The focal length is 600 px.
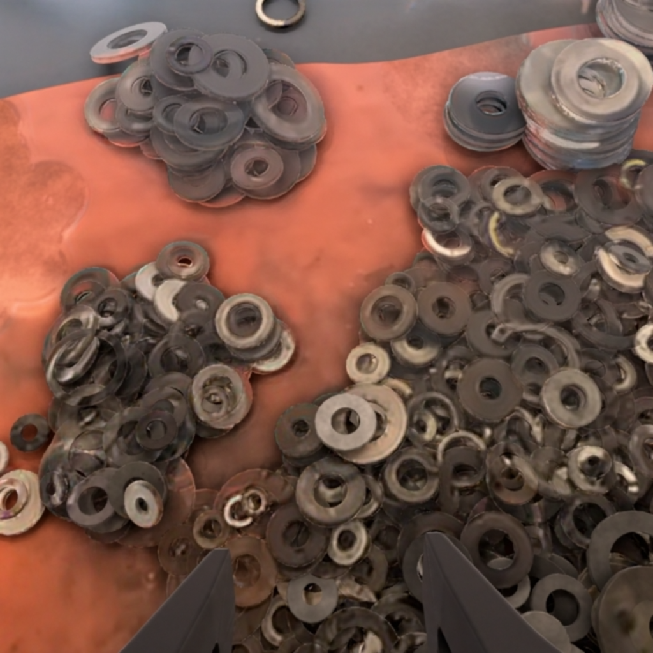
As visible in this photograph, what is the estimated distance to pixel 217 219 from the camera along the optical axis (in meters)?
0.196

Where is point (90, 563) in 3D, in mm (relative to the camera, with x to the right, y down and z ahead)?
(-63, 63, 160)

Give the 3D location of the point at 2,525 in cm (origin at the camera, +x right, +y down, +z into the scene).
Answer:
(-8.8, 5.4, 16.1)

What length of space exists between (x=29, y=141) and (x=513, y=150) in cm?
16.7

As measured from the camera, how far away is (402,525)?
0.154m

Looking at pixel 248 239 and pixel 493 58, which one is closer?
pixel 248 239

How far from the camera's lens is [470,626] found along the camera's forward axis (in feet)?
0.237

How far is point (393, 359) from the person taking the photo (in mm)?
173

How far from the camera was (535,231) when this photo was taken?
18.4cm

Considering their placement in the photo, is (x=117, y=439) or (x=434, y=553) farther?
(x=117, y=439)

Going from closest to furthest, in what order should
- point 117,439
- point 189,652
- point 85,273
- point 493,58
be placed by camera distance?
1. point 189,652
2. point 117,439
3. point 85,273
4. point 493,58

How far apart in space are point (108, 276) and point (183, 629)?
130 mm

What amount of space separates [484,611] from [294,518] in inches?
3.43

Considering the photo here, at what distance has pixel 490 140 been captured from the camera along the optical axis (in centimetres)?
19.3

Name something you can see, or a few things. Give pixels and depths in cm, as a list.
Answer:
- dark metal washer (470, 531): 14.9 cm

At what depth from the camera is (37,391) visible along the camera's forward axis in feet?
0.581

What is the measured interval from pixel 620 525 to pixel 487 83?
0.458 ft

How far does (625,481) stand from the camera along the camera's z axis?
16.0 centimetres
